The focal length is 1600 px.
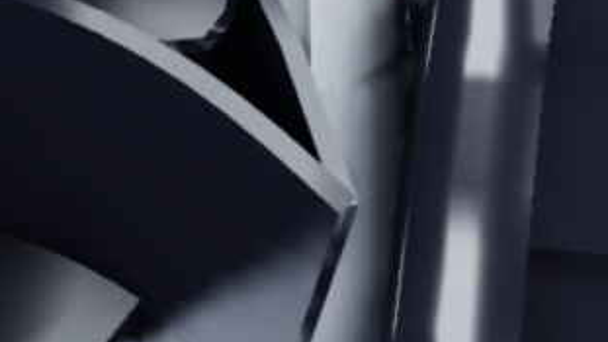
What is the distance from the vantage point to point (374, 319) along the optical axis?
162mm

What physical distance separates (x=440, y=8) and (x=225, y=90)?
0.027 meters

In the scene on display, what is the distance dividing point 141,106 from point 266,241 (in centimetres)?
1.8

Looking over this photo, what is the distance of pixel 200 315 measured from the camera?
6.84 inches

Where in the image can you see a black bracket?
[69,85]

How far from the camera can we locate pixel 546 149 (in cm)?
16.2

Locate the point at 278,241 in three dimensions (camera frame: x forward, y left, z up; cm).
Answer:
(15.2, 0.2, -0.7)

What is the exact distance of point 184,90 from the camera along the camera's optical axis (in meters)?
0.145

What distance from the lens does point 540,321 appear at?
16.3cm

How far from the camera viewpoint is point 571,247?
0.530 ft

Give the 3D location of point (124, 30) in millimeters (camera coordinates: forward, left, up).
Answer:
(146, 16, 13)

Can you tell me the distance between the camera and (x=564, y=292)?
0.164 m

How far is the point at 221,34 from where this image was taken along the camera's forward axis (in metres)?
0.154
